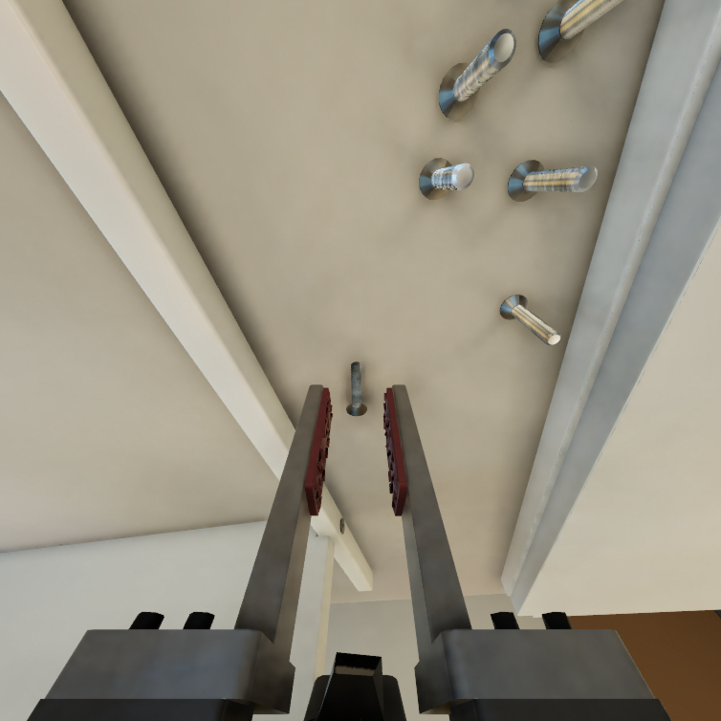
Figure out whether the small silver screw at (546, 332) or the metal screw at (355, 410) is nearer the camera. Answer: small silver screw
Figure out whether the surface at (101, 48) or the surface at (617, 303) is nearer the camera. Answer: surface at (101, 48)
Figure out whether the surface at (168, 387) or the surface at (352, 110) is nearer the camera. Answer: surface at (352, 110)
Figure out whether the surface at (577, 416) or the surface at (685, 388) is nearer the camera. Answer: surface at (685, 388)
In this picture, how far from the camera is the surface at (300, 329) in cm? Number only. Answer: 10.6
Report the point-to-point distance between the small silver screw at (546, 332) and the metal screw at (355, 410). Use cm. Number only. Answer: 8.0
